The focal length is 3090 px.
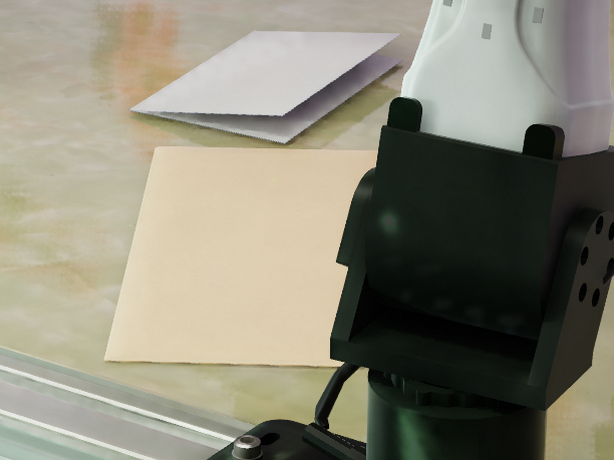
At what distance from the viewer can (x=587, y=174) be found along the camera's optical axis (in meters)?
1.042

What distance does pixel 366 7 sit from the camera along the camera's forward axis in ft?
5.284

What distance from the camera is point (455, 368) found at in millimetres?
1043

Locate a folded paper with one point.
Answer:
(295, 72)

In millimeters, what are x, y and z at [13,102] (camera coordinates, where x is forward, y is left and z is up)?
(1488, 142, 61)

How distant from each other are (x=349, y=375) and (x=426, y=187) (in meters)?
0.116

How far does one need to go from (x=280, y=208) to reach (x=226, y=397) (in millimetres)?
170

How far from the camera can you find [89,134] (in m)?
1.452

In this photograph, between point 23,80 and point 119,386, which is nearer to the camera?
point 119,386

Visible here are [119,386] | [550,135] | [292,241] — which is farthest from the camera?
[292,241]

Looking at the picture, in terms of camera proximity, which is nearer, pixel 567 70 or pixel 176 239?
pixel 567 70

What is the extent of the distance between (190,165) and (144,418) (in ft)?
0.732

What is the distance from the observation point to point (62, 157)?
142.6 cm

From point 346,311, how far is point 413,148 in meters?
0.064

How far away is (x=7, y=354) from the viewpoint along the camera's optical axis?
1.247m

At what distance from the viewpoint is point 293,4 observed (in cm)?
161.4

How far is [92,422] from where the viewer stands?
119.3 centimetres

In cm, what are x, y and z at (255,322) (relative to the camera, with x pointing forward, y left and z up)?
(125.6, 2.1, -3.8)
